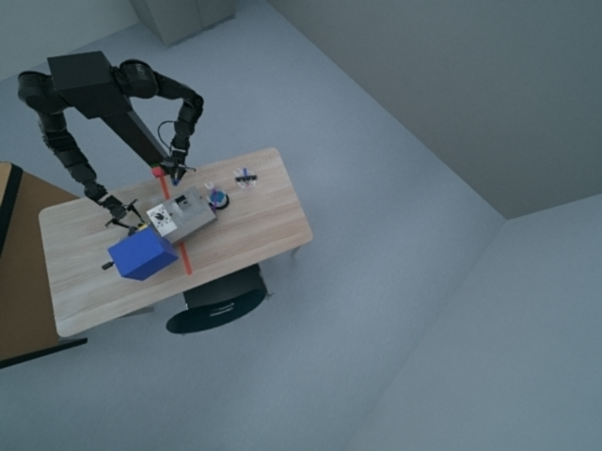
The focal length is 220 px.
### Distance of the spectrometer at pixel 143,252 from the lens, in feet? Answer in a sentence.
The spectrometer at pixel 143,252 is at a depth of 2.8 feet.

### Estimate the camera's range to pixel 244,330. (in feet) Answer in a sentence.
The depth of pixel 244,330 is 5.6 feet.

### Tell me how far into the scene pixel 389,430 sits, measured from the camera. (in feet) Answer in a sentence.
Relative to the camera, pixel 389,430 sits at a depth of 4.7 feet.

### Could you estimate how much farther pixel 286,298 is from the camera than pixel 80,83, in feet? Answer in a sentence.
Measured from the camera, pixel 286,298 sits behind pixel 80,83 by 3.7 feet.

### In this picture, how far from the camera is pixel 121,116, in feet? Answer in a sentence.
Relative to the camera, pixel 121,116 sits at a depth of 2.8 feet.

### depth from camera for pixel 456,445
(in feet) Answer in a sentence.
In camera coordinates, pixel 456,445 has a depth of 3.6 feet.

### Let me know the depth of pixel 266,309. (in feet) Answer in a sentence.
Pixel 266,309 sits 5.8 feet from the camera.

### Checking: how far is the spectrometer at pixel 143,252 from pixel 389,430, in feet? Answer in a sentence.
The Euclidean distance from the spectrometer at pixel 143,252 to pixel 389,430 measures 5.8 feet.

